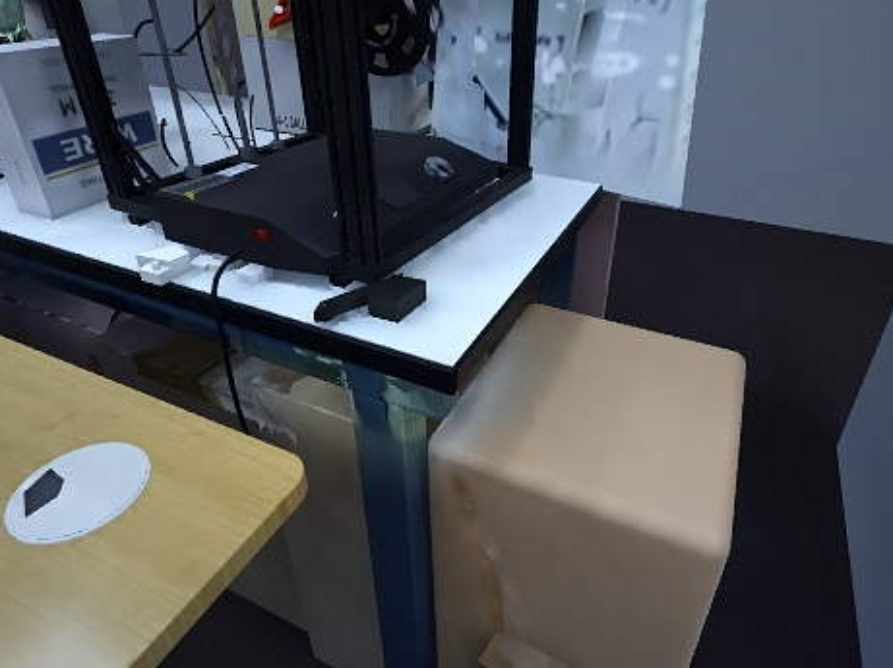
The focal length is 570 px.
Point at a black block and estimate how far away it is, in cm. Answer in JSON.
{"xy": [401, 293], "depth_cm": 56.3}
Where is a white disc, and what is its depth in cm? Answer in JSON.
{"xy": [84, 496], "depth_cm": 42.2}
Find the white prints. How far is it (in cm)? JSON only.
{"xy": [179, 262], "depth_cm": 63.2}
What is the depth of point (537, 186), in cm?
90.6
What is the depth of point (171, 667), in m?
1.04
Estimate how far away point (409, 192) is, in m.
0.72
